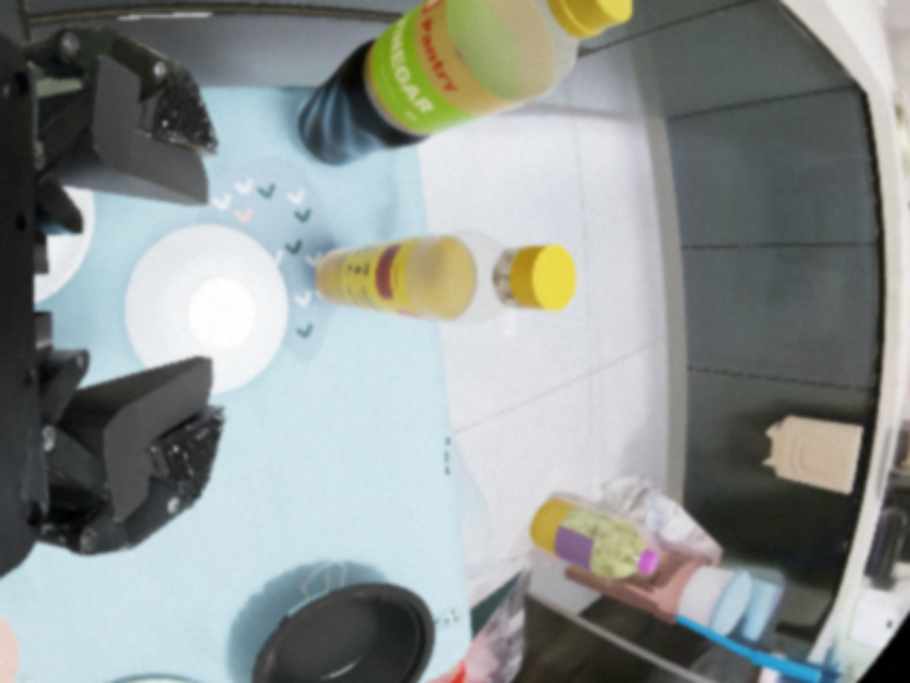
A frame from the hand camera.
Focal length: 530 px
Operator: Compute the displacement from the fingertips to the vinegar bottle at pixel (450, 79) in the end-effector frame.
Robot: right: 0.093 m, up: 0.086 m and forward: 0.030 m
Operator: If the gripper were to line up with the yellow oil bottle at pixel (452, 264), would it shift left or right?
Robot: right
Operator: What's the planar correction from the current tool axis to the white bowl at pixel (172, 317)?
Robot: left: 0.063 m and down: 0.022 m
Operator: What would it take, sideways and vertically, for the arm to point at the spot at pixel (149, 365)?
Robot: left: 0.092 m and down: 0.055 m
Operator: How far must the arm move sideways so the gripper is aligned with the spot at pixel (185, 306)?
Robot: left: 0.055 m
Operator: How far must the jaws travel forward to reach the level of the black bowl at pixel (319, 671)?
Robot: 0.157 m
Operator: In the end effector frame, what up/down move lines me up with the black bowl at pixel (319, 671)?
Robot: down: 0.337 m
